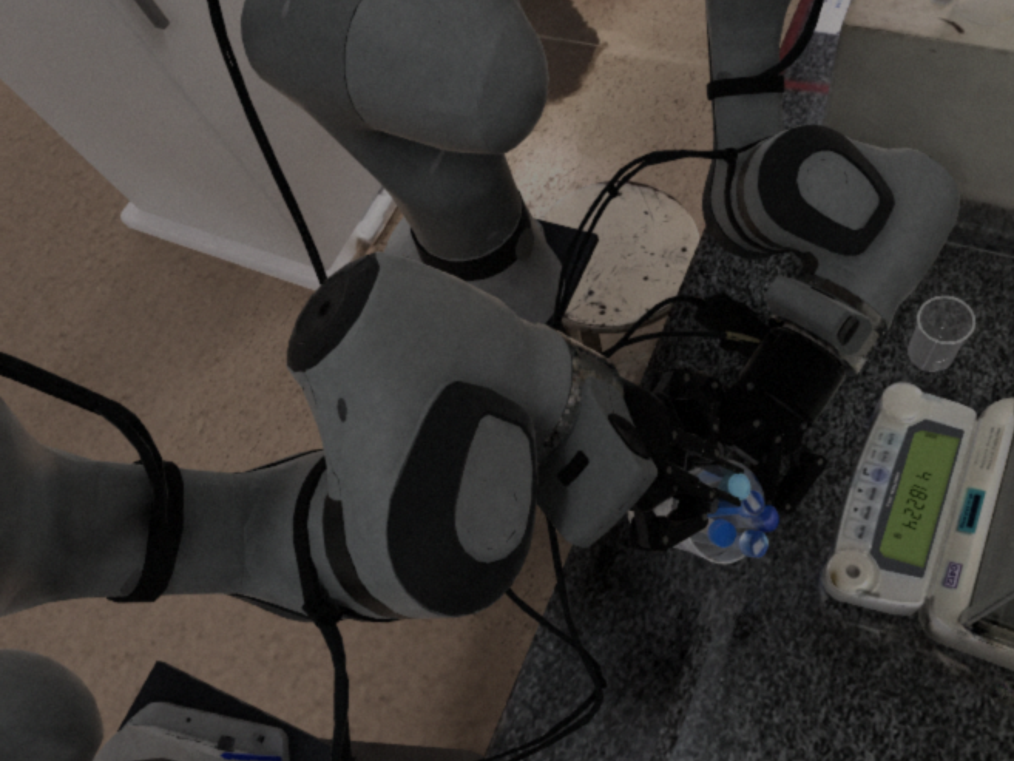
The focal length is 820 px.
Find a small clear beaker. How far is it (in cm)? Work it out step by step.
Location: (928, 351)
Edge pixels: (916, 365), (960, 299)
Size in the image = √((960 - 916)² + (365 - 299)²) = 79 px
Actual size ≈ 7.9 cm
Distance from the camera = focal length × actual size / size in the image = 820 × 7.9 / 79 = 82.0 cm
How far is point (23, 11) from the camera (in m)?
1.529
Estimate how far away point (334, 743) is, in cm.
36.7
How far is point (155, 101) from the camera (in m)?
1.637
